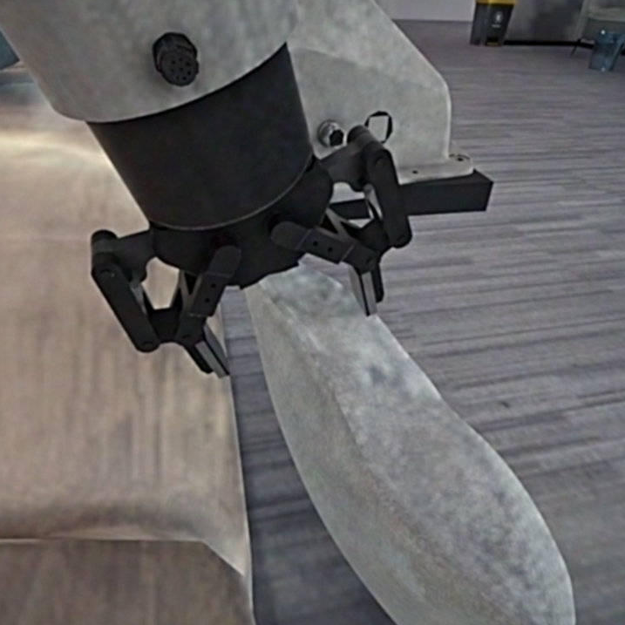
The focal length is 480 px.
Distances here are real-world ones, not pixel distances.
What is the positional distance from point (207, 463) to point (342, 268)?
89.4 centimetres

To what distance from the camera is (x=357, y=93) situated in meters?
0.309

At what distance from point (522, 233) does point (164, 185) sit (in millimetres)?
1344

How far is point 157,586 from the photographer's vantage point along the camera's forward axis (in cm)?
18.9

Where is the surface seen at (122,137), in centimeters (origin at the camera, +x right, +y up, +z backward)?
(-5.9, 5.4, -14.8)

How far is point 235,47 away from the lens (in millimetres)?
129

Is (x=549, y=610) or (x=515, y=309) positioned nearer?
(x=549, y=610)

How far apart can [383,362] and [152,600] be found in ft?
0.684

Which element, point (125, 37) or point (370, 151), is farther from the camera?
point (370, 151)

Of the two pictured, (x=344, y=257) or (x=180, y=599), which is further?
(x=344, y=257)

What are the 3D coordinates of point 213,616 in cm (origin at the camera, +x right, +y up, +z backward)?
(-4.2, -12.9, -19.9)

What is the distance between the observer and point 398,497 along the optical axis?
21.2 centimetres

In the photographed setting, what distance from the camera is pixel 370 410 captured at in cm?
27.5

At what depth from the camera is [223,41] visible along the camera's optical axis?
0.414ft

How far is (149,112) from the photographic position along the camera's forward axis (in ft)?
0.434

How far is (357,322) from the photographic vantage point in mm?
383

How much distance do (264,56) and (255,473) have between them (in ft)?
1.965
